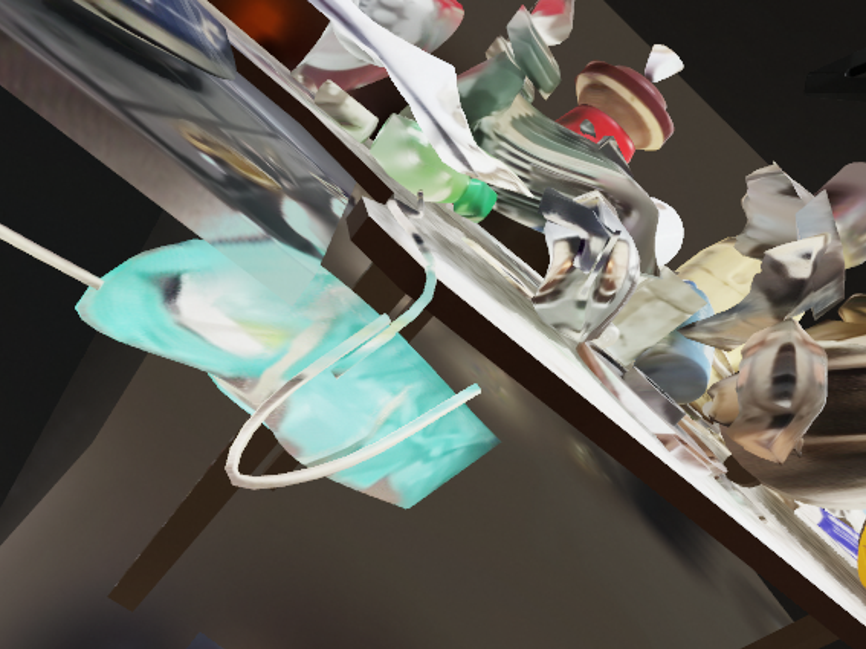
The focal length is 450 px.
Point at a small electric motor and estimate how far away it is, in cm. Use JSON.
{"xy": [575, 309], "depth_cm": 29.7}
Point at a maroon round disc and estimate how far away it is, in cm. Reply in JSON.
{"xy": [648, 112], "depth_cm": 64.8}
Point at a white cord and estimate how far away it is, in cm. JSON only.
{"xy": [319, 364], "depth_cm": 21.2}
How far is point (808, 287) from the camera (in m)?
0.326
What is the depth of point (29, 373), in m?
0.416
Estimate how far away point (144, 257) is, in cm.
20.2
